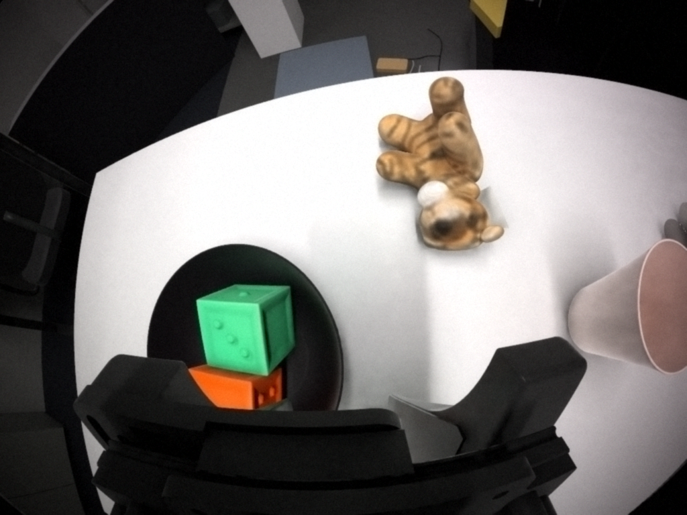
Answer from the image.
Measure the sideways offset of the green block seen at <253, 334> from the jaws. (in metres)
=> 0.056 to the left
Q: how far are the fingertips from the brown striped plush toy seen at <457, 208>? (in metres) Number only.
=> 0.150
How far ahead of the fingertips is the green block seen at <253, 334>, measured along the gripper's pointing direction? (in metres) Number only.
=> 0.050
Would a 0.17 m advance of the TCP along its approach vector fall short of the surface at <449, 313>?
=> no
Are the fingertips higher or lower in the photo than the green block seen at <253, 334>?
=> lower
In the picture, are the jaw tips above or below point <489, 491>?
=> above
